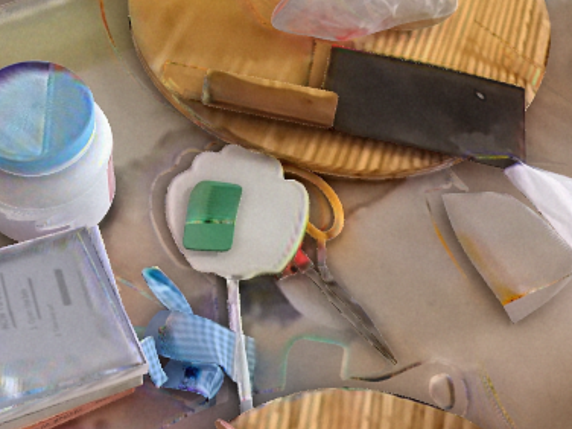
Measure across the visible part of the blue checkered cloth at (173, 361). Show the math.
Real span: about 6.7 cm
Opposite edges: (155, 386), (206, 318)
Span in pixels = sqrt((206 - 155)^2 + (386 - 318)^2) = 85 px
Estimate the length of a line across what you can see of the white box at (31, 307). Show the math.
Real span: about 12.6 cm
Opposite edges: (11, 245), (63, 401)
Span in pixels = sqrt((63 - 11)^2 + (401 - 245)^2) = 164 px
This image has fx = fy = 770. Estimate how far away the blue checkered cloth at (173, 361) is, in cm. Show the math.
Distance from the camera = focal length * real span / span in pixels = 770 * 6.7 / 85 = 60.7 cm
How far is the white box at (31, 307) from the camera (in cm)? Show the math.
Distance from the camera = focal length * real span / span in pixels = 770 * 12.6 / 164 = 59.2 cm
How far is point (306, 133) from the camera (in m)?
0.712
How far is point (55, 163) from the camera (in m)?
0.577
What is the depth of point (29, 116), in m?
0.582
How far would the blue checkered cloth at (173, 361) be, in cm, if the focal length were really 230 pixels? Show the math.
Distance from the camera = focal length * real span / span in pixels = 230 * 6.7 / 85 = 18.1 cm
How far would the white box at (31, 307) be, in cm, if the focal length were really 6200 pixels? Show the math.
Distance from the camera = focal length * real span / span in pixels = 6200 * 12.6 / 164 = 476.3 cm
